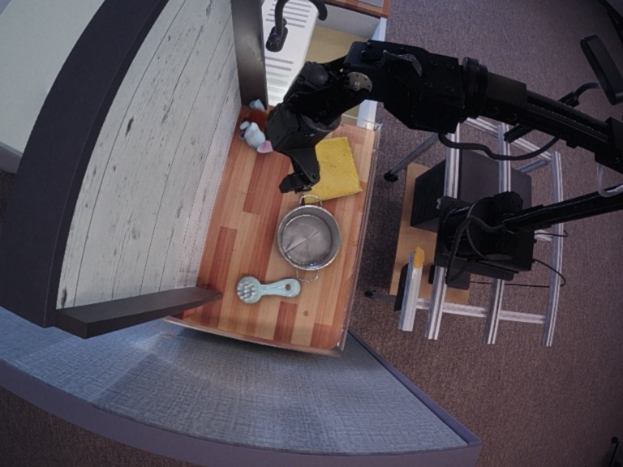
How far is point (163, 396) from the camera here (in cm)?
26.8

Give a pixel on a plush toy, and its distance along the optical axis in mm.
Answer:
(255, 130), 477 mm

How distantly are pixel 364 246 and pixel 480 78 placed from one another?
904 millimetres

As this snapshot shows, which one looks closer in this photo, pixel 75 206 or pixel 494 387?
pixel 75 206

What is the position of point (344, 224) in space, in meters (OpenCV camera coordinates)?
(0.054, -0.015, 0.510)

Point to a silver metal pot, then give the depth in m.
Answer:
(304, 228), 0.499 m

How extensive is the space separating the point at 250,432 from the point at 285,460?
0.043m

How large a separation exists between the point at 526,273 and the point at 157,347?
1.385 meters

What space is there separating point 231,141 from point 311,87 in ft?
1.046

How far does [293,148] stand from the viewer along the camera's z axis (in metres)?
0.289

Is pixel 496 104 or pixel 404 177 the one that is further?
pixel 404 177

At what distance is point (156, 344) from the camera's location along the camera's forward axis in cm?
40.7

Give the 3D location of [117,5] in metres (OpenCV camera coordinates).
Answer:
(-0.127, -0.149, 0.137)

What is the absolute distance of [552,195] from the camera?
122.7 centimetres

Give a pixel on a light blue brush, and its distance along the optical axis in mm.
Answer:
(251, 293), 461 mm

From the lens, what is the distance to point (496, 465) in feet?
3.334

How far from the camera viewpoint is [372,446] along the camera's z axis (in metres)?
0.248

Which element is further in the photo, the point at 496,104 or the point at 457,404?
the point at 457,404

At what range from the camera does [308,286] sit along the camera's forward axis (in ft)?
1.605

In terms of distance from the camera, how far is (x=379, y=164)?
1.101 m
